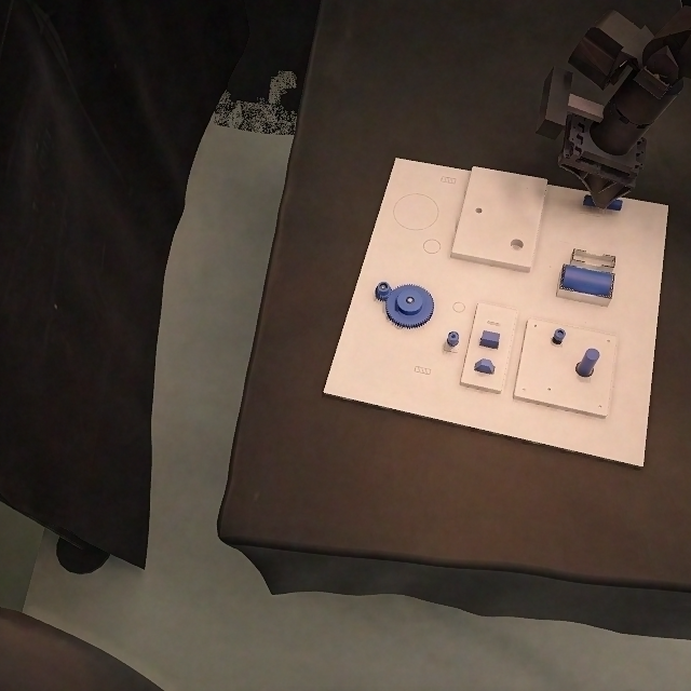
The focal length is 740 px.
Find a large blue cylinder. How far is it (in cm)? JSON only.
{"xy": [578, 283], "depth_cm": 92.7}
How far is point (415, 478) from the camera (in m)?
0.86
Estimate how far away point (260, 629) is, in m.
1.49
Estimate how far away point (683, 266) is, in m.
0.97
